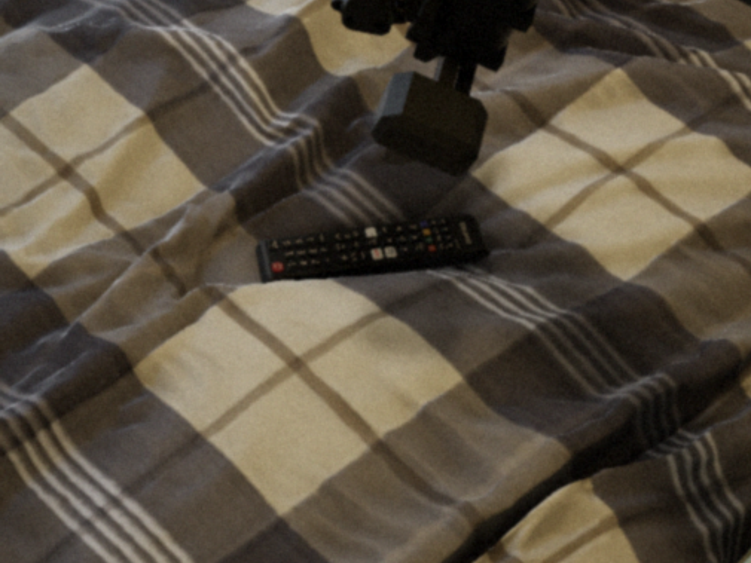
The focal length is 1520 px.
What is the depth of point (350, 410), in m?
1.00
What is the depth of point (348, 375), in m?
1.01
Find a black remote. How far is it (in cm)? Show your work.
Position in the image: (374, 245)
Opposite edges: (257, 265), (484, 237)
Size in the image = √((484 - 257)² + (265 - 237)²) = 229 px
Physical size ≈ 16.9 cm
Distance = focal length × physical size / size in the image = 1520 × 16.9 / 229 = 112.2 cm
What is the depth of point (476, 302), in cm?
107.9
